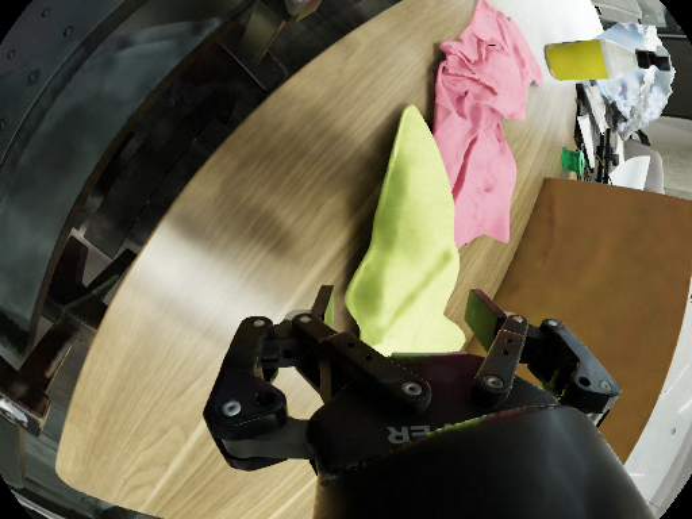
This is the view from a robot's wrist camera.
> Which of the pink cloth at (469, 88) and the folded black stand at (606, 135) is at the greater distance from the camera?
folded black stand
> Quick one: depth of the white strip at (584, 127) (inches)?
15
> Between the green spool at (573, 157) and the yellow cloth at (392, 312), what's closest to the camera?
yellow cloth
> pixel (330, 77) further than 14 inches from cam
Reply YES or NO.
NO
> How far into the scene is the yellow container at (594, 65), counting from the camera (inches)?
10
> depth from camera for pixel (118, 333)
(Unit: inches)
6
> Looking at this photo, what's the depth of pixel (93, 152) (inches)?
3
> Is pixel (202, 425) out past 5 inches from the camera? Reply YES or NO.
YES
